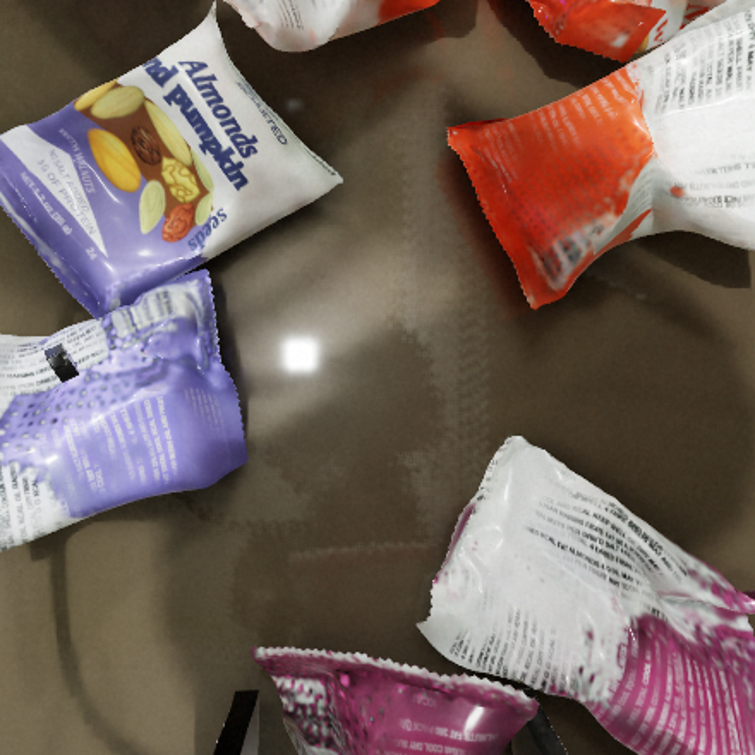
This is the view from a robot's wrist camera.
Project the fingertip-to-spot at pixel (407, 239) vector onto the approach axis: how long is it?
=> Around 0.011 meters.
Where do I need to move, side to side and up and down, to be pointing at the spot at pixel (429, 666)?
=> Right: 0.017 meters, up: 0.005 meters.
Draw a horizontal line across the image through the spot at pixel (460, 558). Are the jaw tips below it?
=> Yes.
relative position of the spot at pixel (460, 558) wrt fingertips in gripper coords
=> Right: 0.028 meters, up: 0.042 meters, forward: 0.007 meters.
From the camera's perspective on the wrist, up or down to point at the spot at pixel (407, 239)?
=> Up.
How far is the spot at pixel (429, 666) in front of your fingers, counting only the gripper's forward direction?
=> Around 0.009 meters.
